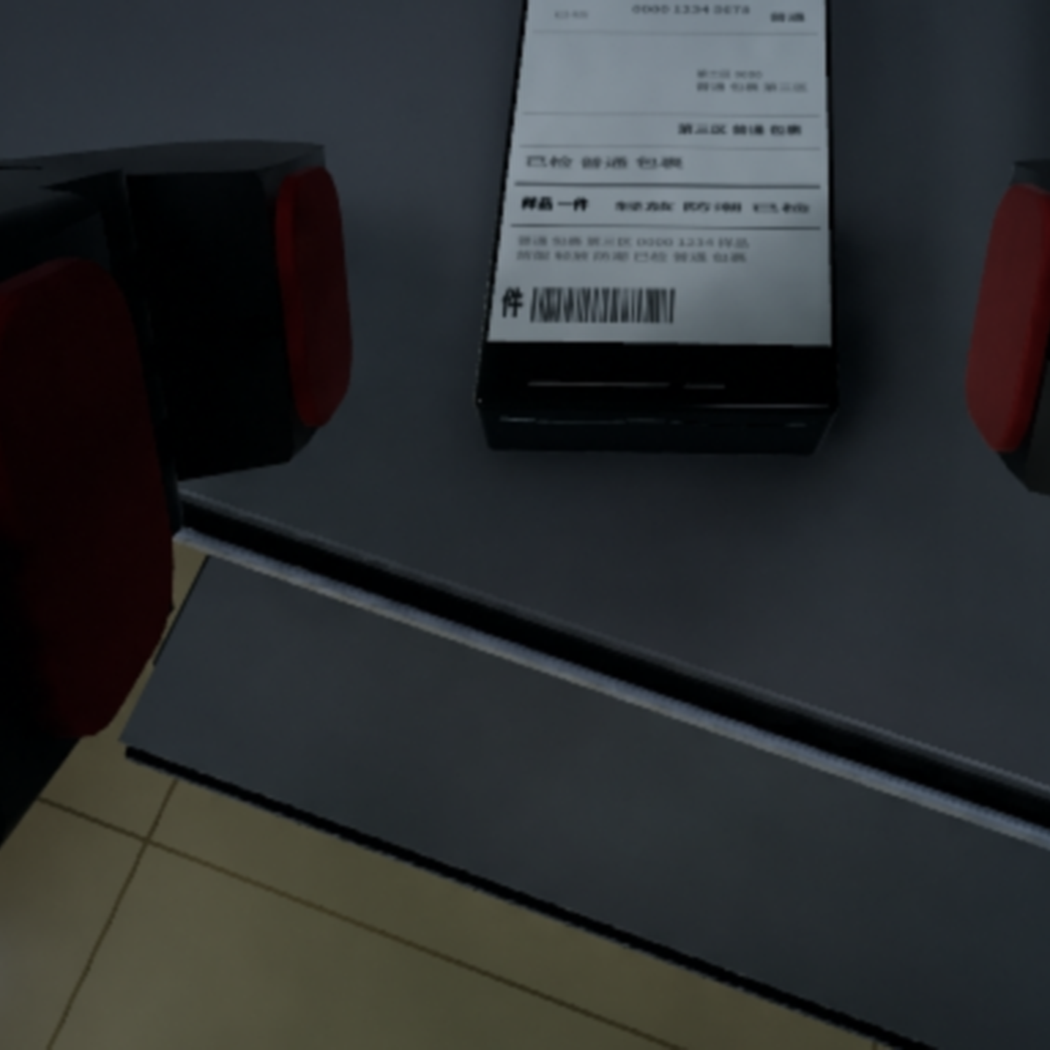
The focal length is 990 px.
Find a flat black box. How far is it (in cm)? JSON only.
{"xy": [695, 173], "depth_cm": 24.3}
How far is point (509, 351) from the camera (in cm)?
22.8
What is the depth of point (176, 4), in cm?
31.0
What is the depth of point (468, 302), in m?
0.266
